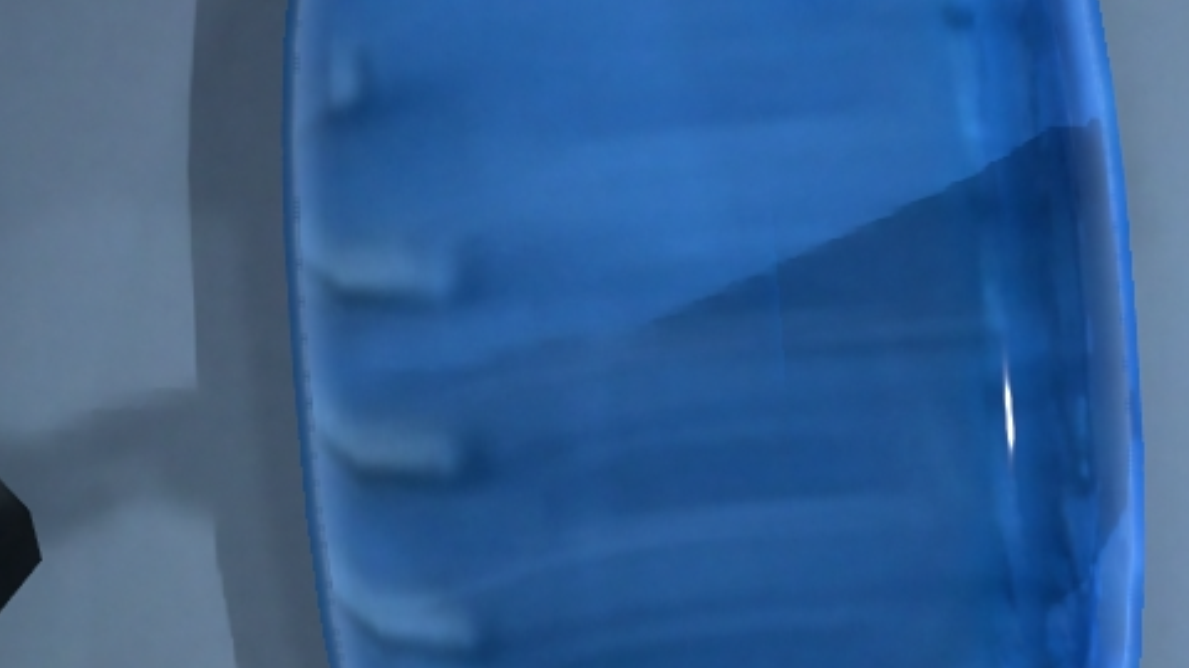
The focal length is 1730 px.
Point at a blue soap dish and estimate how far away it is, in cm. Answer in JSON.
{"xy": [671, 336], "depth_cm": 10.6}
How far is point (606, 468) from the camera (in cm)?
10.6
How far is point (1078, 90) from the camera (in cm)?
11.3
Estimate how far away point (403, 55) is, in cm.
10.6
